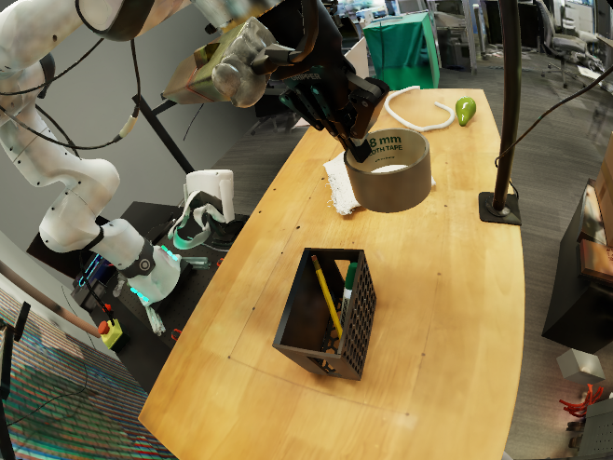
the yellow pencil at (321, 282) depth (from camera): 341 mm
the white cord at (404, 123) depth from viewpoint: 696 mm
d(the white cord at (404, 123), the white vr headset at (206, 181)): 573 mm
direct distance the green fruit at (463, 106)–the yellow pencil at (321, 282): 629 mm
est. distance the tape roll at (414, 182) to the point at (251, 292): 381 mm
depth of the green fruit at (463, 106): 602 mm
viewer distance to the white vr headset at (206, 181): 690 mm
the tape roll at (414, 182) vs the emergency stop button at (115, 344) closest: The tape roll
